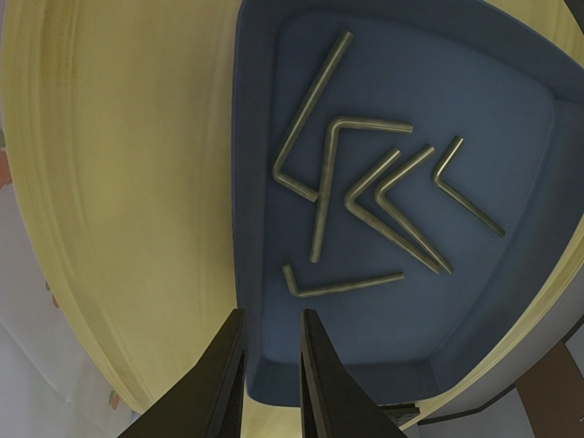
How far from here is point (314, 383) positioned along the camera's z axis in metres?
0.06

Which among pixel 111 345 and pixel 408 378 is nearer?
pixel 408 378

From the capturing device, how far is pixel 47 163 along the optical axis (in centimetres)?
12.4

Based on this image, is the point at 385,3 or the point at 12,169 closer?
the point at 385,3

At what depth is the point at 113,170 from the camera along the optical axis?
0.419 ft

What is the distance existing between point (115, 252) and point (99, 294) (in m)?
0.07

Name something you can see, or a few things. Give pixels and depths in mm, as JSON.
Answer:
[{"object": "hex key", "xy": [439, 181], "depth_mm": 118}]

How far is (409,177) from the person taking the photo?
12.3cm

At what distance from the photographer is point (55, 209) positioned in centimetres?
14.2

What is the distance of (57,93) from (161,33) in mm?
79

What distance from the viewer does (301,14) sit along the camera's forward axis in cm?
8.7

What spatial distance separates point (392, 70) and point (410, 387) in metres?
0.24

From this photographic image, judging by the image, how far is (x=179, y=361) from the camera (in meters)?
0.23

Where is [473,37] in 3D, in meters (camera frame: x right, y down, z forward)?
(0.076, -0.076, 0.076)

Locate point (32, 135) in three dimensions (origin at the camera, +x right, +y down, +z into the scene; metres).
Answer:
(-0.175, -0.056, 0.113)

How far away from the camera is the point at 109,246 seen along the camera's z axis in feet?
0.51

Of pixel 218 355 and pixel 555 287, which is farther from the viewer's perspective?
pixel 555 287

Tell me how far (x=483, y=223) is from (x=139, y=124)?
0.20 metres
